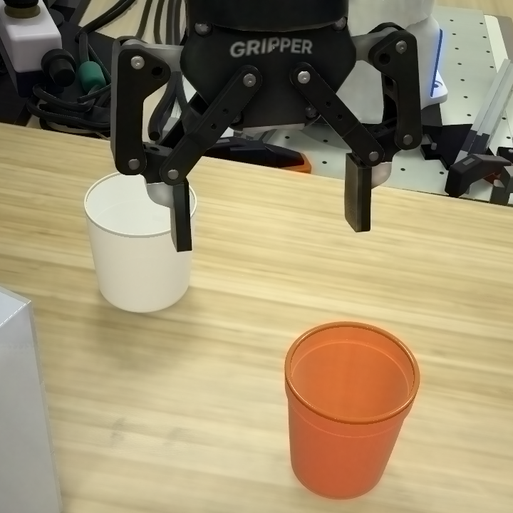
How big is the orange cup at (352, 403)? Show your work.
Physical size ≈ 10.3 cm
Endpoints: (349, 321), (357, 497)
Size in pixels = √((357 − 349)² + (497 − 321)²) = 176 px
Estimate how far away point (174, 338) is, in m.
0.63
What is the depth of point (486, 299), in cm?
69.6
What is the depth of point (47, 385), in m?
0.58
